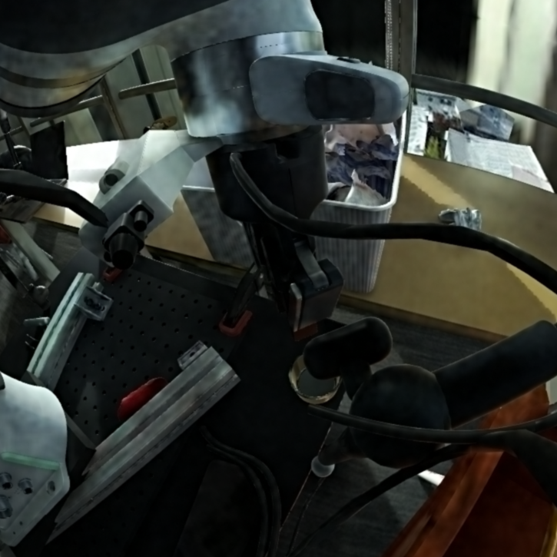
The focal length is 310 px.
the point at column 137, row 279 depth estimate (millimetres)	466
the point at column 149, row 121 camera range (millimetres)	1101
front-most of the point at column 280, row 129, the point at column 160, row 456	point at column 280, row 129
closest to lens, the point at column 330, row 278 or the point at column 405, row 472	point at column 405, row 472
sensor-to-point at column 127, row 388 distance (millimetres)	347
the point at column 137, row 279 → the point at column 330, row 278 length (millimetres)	392
